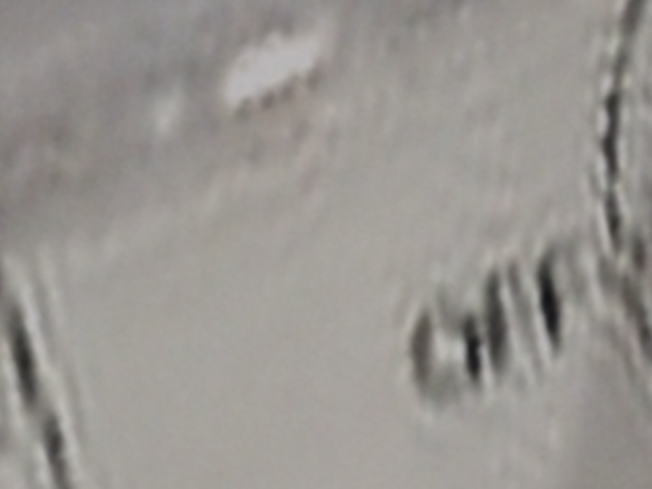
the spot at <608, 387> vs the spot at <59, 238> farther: spot at <608, 387>
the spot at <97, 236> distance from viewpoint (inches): 6
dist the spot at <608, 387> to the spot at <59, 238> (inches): 2
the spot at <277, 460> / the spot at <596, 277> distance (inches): 1
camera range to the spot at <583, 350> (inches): 6
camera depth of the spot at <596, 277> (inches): 6
